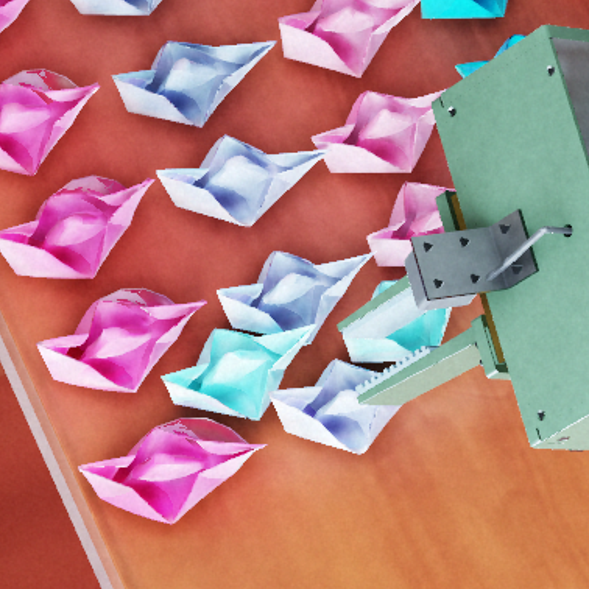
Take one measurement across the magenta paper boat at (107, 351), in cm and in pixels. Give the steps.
True size ≈ 5.8 cm
Endpoints: (65, 381), (175, 304)
Size in the image = sqrt((175 - 65)^2 + (381 - 304)^2) = 134 px
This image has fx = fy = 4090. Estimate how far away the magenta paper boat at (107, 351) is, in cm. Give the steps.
Distance = focal length * true size / size in the image = 4090 * 5.8 / 134 = 177.0 cm
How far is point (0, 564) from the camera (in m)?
2.557
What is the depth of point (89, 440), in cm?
176.0
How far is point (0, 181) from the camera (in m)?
1.829
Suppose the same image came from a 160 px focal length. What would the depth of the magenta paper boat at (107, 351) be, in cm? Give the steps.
Distance = focal length * true size / size in the image = 160 * 5.8 / 134 = 6.9 cm
